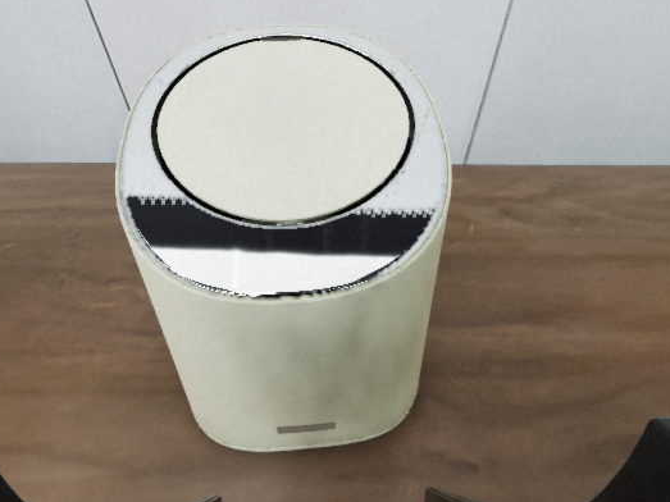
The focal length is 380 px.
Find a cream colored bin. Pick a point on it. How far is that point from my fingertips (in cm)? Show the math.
Where the fingertips would meet: pixel (324, 501), depth ≈ 13.9 cm
Cream colored bin: pixel (349, 337), depth ≈ 13.2 cm
Forward = object depth − fingertip depth = 13.2 − 13.9 = -0.7 cm
Right of the fingertips ≈ 0.9 cm
Down from the fingertips ≈ -6.2 cm
Straight-line distance = √(forward² + right² + down²) = √((-0.7)² + 0.9² + (-6.2)²) = 6.3 cm
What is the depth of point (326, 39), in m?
0.177
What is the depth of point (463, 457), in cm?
19.3
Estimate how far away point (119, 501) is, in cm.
18.0
